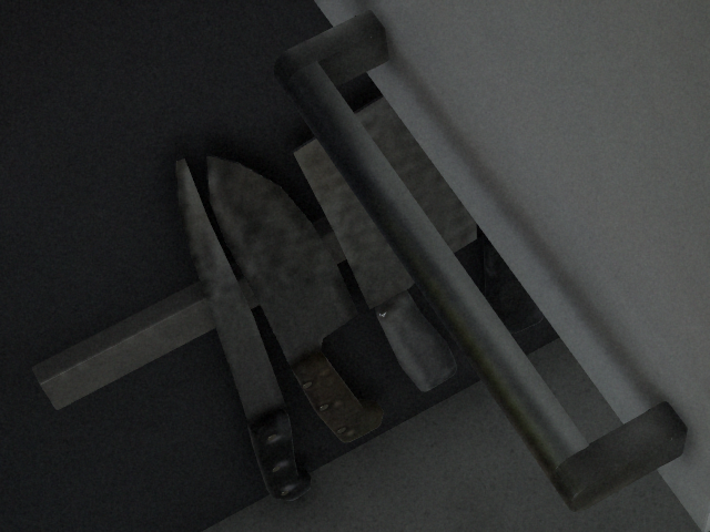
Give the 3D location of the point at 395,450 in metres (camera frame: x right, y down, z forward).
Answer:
(0.027, 0.123, 0.984)

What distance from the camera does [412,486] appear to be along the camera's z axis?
970mm

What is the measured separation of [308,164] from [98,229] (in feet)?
0.337

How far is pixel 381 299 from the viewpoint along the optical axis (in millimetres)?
828

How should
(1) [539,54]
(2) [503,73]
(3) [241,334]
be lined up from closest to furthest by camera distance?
(1) [539,54] < (2) [503,73] < (3) [241,334]

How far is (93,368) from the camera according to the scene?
2.432 feet

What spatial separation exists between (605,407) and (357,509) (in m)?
0.178

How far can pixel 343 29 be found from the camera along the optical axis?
0.467 metres

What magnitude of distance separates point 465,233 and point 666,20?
0.536 m

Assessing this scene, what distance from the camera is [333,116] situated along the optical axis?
44.9 centimetres

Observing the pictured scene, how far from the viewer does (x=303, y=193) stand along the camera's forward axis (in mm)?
738

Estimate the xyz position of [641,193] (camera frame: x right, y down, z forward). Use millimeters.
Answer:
(65, -17, 337)

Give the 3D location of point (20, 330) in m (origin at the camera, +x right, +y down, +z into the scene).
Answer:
(-0.160, 0.031, 0.708)

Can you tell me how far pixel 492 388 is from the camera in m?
0.402

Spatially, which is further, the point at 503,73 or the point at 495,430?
the point at 495,430

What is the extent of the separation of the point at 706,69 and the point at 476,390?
0.733 m

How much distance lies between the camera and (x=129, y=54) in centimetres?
60.4

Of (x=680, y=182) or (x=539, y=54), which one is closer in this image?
(x=680, y=182)

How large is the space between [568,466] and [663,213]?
0.084 meters

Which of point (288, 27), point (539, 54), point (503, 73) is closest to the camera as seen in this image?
point (539, 54)

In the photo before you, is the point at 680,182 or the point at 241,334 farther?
the point at 241,334

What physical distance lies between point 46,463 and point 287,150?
0.239 meters

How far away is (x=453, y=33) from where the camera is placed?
0.406 m
